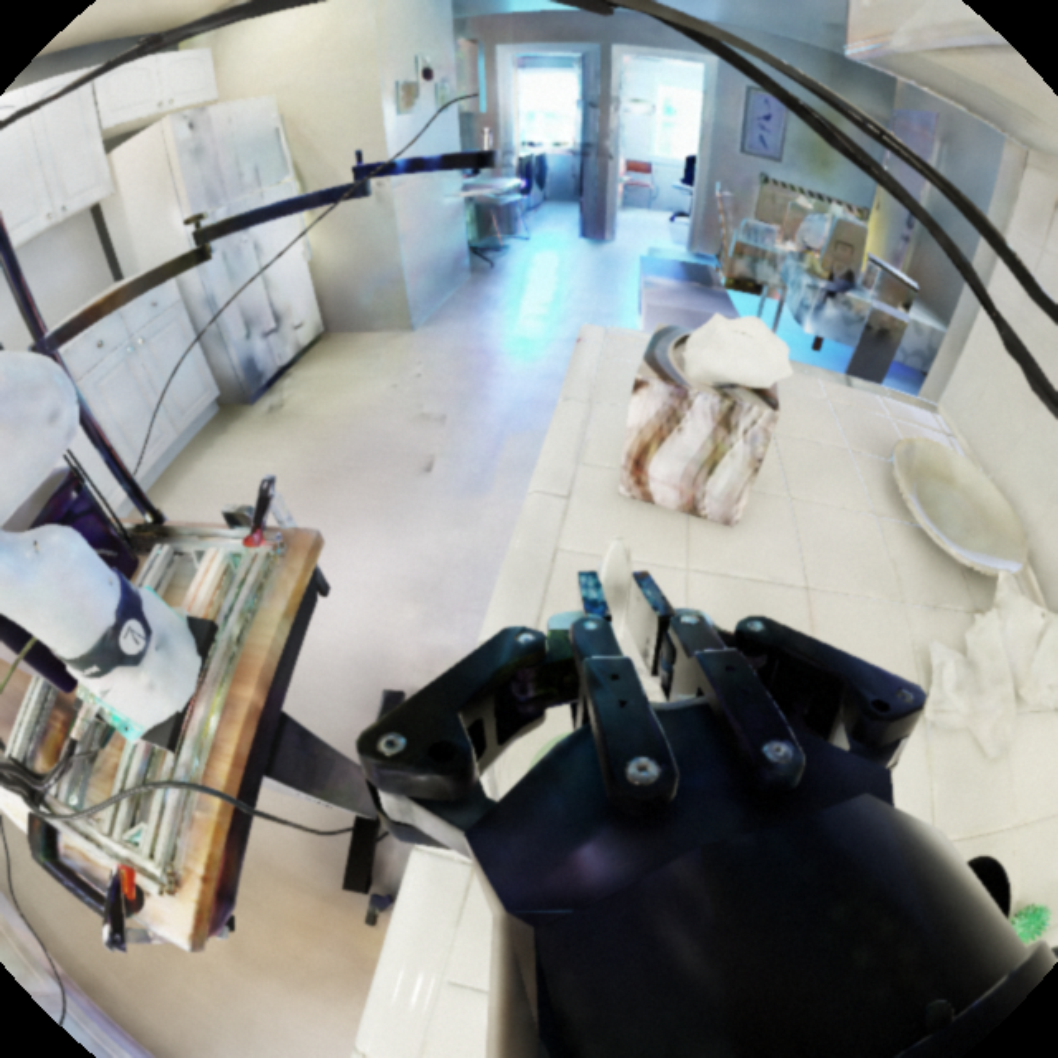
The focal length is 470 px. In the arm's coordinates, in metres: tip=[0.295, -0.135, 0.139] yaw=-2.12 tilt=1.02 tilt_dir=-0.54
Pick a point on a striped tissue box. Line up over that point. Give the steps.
Striped tissue box: pixel (685, 433)
Spot straight below the gripper: (578, 725)
Error right in the image ≈ 0.095 m
Error up in the image ≈ 0.193 m
Image right, in the arm's axes = (cos(yaw), sin(yaw)) = (cos(-2.12), sin(-2.12)) = (-0.522, -0.853)
Image up, in the arm's axes = (-sin(yaw), cos(yaw)) = (0.853, -0.522)
Move = error right · image right + error up · image up = 0.095 · (-0.522, -0.853) + 0.193 · (0.853, -0.522) = (0.115, -0.182) m
Target = tip + move = (0.295, -0.135) + (0.115, -0.182) = (0.410, -0.317) m
Distance to move = √(0.115² + (-0.182)²) = 0.215 m
Lined up before the move (within 0.02 m)? 0.215 ≥ 0.02, so no
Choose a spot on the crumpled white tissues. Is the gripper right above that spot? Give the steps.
Crumpled white tissues: pixel (984, 683)
Spot straight below the gripper: (578, 725)
Error right in the image ≈ 0.371 m
Error up in the image ≈ -0.032 m, ignoring height (the point only appears above the landing spot because of the viewpoint)
Image right, in the arm's axes = (cos(yaw), sin(yaw)) = (cos(-2.12), sin(-2.12)) = (-0.522, -0.853)
Image up, in the arm's axes = (-sin(yaw), cos(yaw)) = (0.853, -0.522)
Move = error right · image right + error up · image up = 0.371 · (-0.522, -0.853) + (-0.032) · (0.853, -0.522) = (-0.221, -0.300) m
Target = tip + move = (0.295, -0.135) + (-0.221, -0.300) = (0.074, -0.435) m
Distance to move = √((-0.221)² + (-0.300)²) = 0.373 m
Lined up (within 0.02 m)? 0.373 ≥ 0.02, so no
